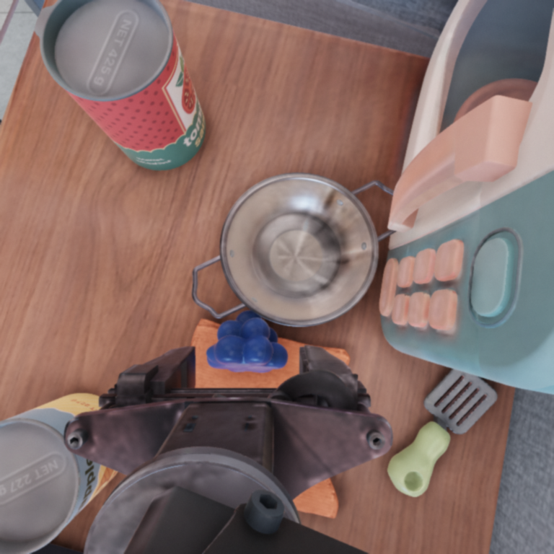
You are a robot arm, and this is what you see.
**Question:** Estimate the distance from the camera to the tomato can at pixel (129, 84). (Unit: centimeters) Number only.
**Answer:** 16.9

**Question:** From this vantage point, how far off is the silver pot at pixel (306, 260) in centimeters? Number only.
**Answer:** 23.3

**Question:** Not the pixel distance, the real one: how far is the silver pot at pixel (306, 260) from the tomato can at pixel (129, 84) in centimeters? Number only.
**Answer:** 14.4

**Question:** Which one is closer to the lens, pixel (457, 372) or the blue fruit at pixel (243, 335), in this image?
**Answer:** blue fruit at pixel (243, 335)

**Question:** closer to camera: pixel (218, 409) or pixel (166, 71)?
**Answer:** pixel (218, 409)

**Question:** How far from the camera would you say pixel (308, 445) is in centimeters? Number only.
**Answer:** 10.3

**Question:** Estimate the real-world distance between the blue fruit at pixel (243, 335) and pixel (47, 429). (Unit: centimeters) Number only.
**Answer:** 10.8

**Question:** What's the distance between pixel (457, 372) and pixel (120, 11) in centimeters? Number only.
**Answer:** 28.8

